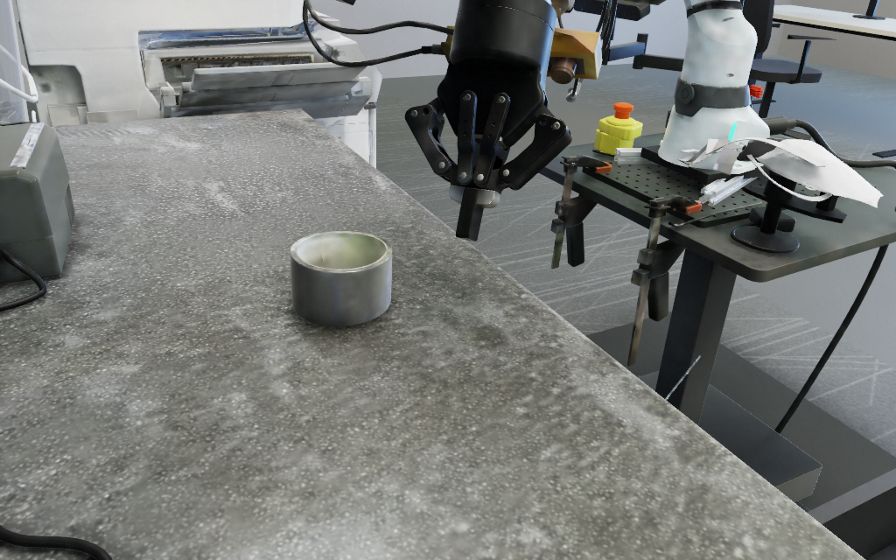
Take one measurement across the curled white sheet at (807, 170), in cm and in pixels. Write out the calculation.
Actual size ≈ 25.4 cm
Edge pixels: (707, 140), (880, 192)
Size in the image = sqrt((880 - 707)^2 + (192 - 140)^2) = 181 px
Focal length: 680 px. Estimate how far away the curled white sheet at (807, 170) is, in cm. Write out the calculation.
Depth = focal length * actual size / size in the image = 680 * 25.4 / 181 = 95.4 cm
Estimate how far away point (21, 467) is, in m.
0.393
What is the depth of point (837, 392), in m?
1.954
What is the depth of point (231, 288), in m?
0.591
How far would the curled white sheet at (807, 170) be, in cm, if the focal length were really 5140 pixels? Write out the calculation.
Depth = focal length * actual size / size in the image = 5140 * 25.4 / 181 = 721.3 cm
